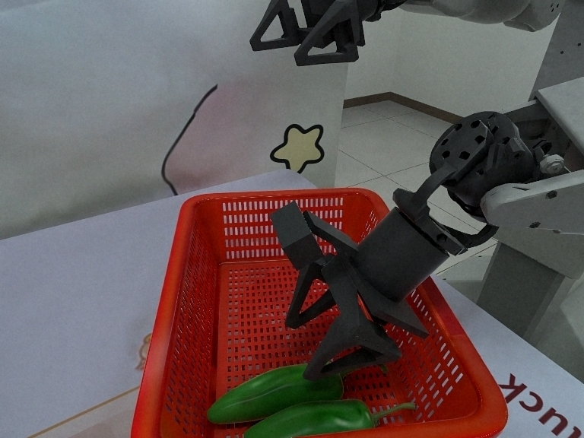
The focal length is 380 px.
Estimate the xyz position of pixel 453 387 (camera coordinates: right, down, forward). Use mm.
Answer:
(131, 136, 306)

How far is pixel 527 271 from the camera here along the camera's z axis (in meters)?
0.697

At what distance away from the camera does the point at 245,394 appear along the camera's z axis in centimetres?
33.8

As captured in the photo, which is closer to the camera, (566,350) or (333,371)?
(333,371)

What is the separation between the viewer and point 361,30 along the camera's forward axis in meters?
0.457

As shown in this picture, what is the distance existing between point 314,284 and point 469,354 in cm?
23.1

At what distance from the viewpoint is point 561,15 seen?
524 millimetres

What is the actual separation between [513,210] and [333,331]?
151 millimetres

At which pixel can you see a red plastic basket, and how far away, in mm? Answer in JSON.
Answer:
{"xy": [204, 245], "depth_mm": 488}

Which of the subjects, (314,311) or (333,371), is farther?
(314,311)

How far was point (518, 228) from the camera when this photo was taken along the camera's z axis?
26.25 inches

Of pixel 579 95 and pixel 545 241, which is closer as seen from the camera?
pixel 579 95

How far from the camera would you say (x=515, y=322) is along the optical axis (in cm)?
75.0

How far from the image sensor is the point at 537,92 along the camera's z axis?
280 mm

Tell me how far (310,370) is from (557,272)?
0.560 m

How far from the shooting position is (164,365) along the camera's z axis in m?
0.292

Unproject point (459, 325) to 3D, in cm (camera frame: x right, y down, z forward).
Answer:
(14.7, 9.3, 33.1)

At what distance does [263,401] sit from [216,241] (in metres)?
0.240
